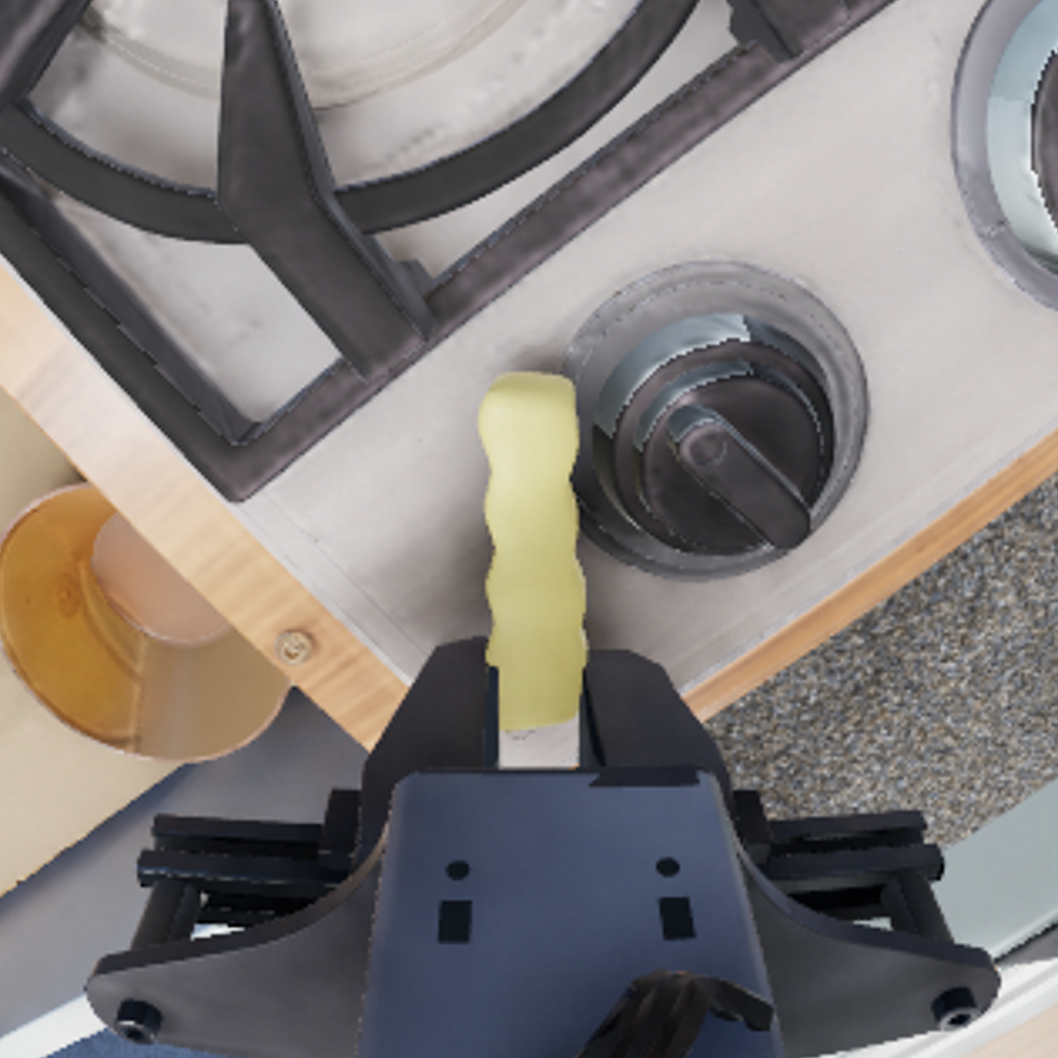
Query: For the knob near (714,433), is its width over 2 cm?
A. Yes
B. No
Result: A
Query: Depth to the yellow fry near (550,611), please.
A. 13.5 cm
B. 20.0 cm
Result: A
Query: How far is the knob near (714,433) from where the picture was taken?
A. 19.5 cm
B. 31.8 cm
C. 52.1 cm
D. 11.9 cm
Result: D
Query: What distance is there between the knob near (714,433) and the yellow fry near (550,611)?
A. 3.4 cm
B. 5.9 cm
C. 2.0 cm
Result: A
